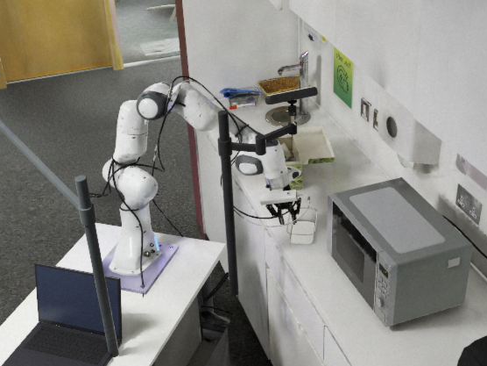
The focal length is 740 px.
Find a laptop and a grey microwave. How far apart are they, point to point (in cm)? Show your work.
Laptop: pixel (74, 343), depth ≈ 252.4 cm
Grey microwave: pixel (378, 223), depth ≈ 236.9 cm
Gap across the image ≈ 108.8 cm
Depth gap = 252.4 - 236.9 = 15.5 cm
Distance = √(gap across the image² + depth gap²) = √(108.8² + 15.5²) = 109.9 cm
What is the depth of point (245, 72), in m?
3.75
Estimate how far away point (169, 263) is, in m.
2.90
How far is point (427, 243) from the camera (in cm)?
226.9
